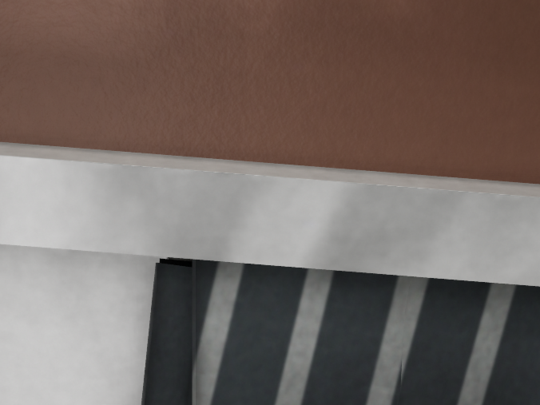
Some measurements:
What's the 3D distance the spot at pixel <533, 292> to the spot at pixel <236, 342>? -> It comes to 8.9cm.
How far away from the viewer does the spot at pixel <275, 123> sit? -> About 22.3cm from the camera.
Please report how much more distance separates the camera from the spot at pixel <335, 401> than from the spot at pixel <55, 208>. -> Close to 4.9cm.
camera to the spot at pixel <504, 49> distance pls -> The depth is 21.7cm.
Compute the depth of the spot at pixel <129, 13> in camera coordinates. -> Its depth is about 21.1cm.
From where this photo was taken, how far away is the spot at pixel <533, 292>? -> Depth: 22.2cm.
